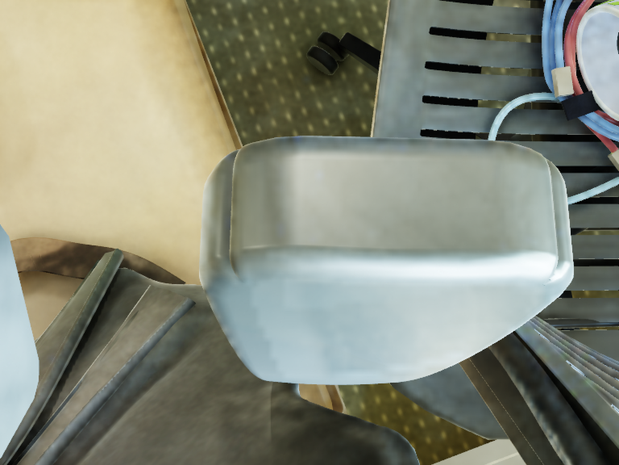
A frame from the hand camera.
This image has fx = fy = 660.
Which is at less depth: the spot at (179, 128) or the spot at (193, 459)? The spot at (193, 459).
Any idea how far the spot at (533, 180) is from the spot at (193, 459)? It comes to 246 mm.
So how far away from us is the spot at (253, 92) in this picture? 991 mm from the camera.
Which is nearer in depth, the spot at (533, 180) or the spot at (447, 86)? Closer: the spot at (533, 180)
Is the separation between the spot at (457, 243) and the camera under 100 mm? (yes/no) yes
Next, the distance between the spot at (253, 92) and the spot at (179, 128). About 476 mm apart.
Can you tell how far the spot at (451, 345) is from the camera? About 116 mm from the camera.
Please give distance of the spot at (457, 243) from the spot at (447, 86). approx 457 mm
